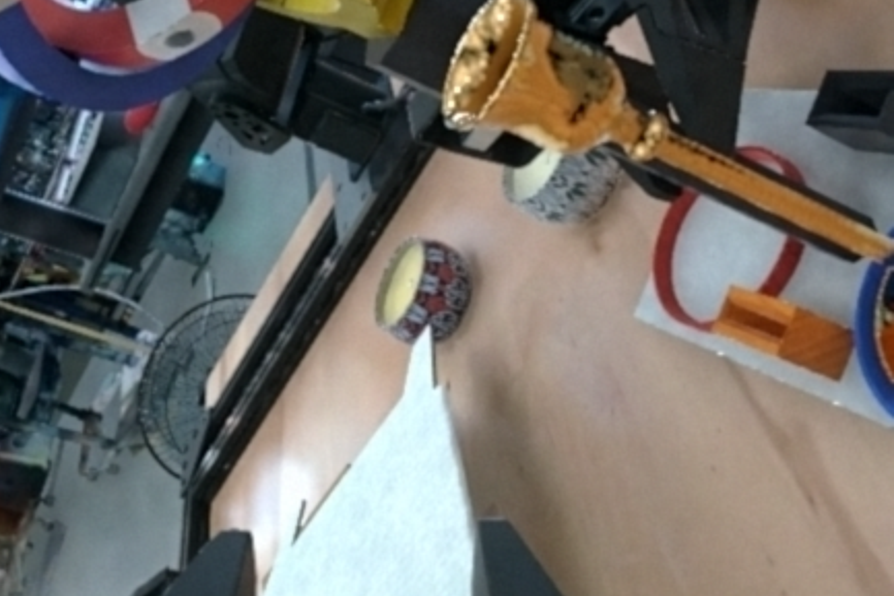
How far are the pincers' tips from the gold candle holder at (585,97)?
0.109 meters
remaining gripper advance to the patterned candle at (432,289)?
0.377 meters
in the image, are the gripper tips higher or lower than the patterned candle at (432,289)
lower
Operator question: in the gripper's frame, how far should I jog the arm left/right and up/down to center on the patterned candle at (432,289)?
right: 0.037 meters, down: 0.185 meters
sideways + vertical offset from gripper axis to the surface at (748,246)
right: 0.135 meters, down: 0.070 meters
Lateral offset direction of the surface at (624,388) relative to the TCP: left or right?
right
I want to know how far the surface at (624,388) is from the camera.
0.411 meters
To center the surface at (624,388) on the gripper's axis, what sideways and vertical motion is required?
right: 0.107 meters, down: 0.153 meters
